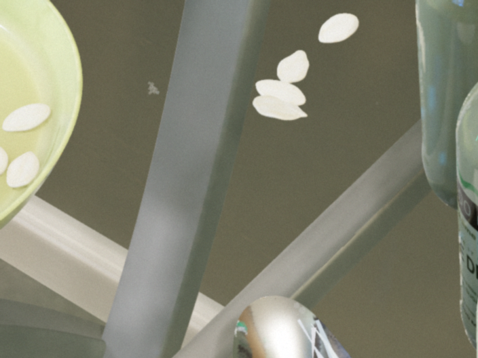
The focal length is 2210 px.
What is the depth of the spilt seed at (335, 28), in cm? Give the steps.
Real size ≈ 1.8 cm
Endpoints: (319, 40), (355, 16)
Size in the image = √((355 − 319)² + (40 − 16)²) = 43 px
Distance from the camera = focal length × real size ÷ size in the image = 2210 × 1.8 ÷ 43 = 92.5 cm
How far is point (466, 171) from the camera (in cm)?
68.5
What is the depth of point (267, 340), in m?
0.742
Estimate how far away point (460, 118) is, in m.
0.684
